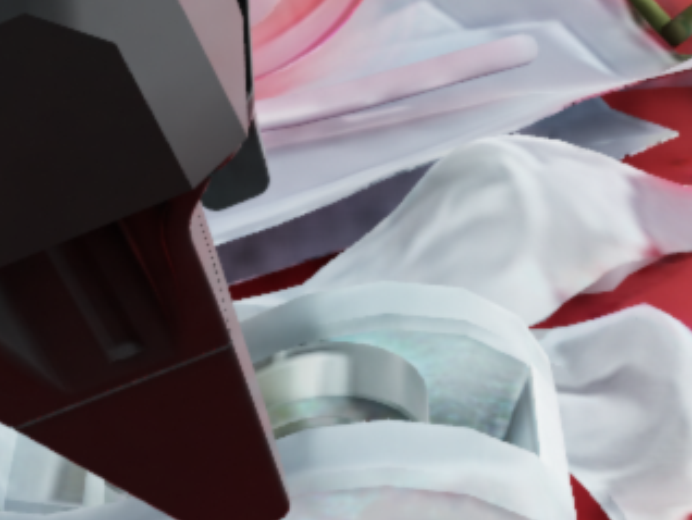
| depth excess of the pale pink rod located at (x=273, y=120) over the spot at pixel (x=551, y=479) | 12.5 cm |
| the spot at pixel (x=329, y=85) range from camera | 45.5 cm |
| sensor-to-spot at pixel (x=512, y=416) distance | 35.0 cm |
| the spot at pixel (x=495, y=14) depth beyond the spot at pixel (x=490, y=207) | 9.9 cm |
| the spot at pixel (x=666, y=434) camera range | 38.2 cm |
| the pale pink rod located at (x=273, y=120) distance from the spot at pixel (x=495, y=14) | 7.2 cm |
